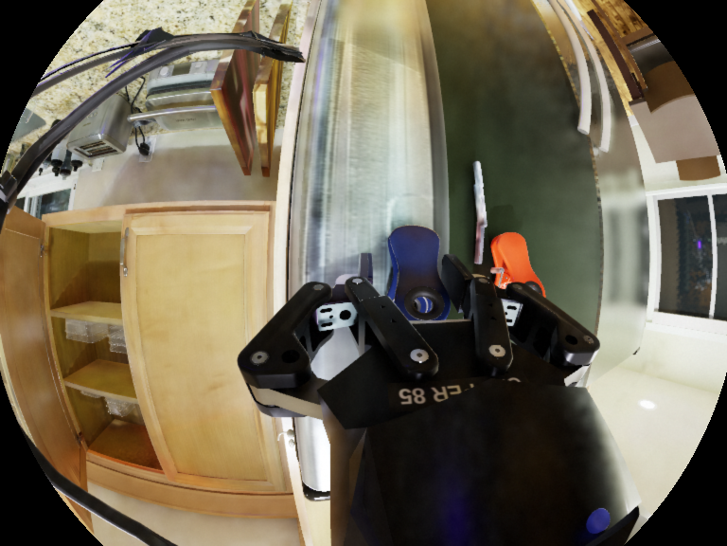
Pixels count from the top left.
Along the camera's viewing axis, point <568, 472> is 2.0 centimeters out.
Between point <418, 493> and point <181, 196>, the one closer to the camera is point <418, 493>.
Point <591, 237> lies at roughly 28.0 centimeters from the camera.
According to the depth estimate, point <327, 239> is 16.7 centimeters from the camera.
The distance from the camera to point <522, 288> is 11.3 centimeters.
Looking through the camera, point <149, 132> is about 69.3 centimeters away.
